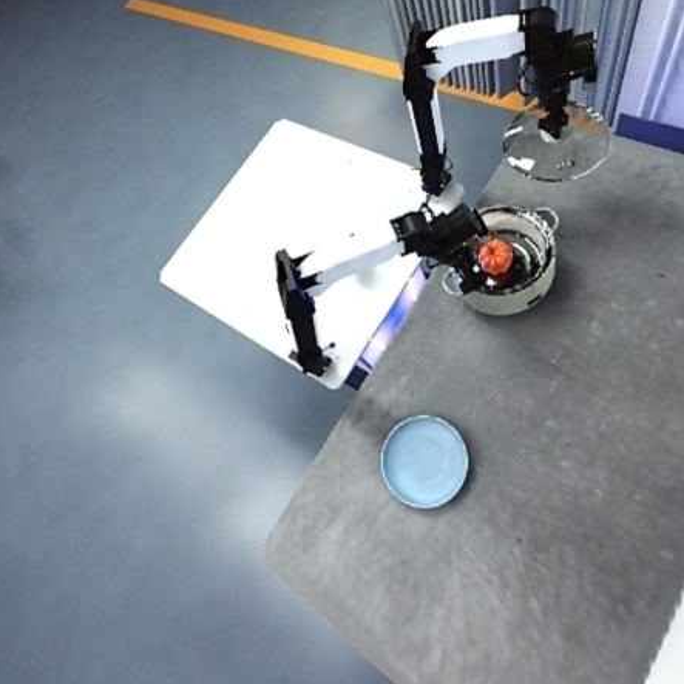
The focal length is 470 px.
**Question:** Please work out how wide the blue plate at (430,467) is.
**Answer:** about 7.7 inches

